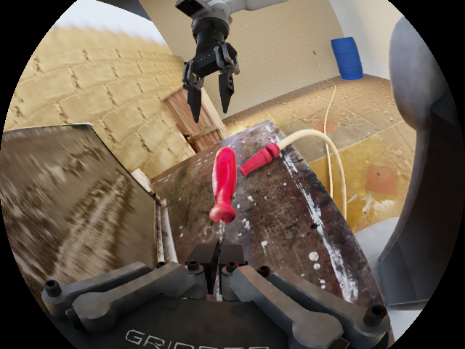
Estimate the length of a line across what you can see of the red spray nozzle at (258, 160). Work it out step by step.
Actual size ≈ 9.8 cm
Opposite edges: (241, 173), (278, 146)
Size in the image = sqrt((278 - 241)^2 + (173 - 146)^2) = 46 px
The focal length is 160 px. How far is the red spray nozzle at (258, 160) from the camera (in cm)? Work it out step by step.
Distance from the camera = focal length * actual size / size in the image = 160 * 9.8 / 46 = 34.1 cm
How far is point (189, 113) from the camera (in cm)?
138.2
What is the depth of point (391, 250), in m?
0.212
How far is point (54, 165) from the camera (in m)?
0.116
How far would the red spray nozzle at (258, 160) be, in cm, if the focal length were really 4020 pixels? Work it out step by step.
Distance from the camera = focal length * actual size / size in the image = 4020 * 9.8 / 46 = 856.4 cm
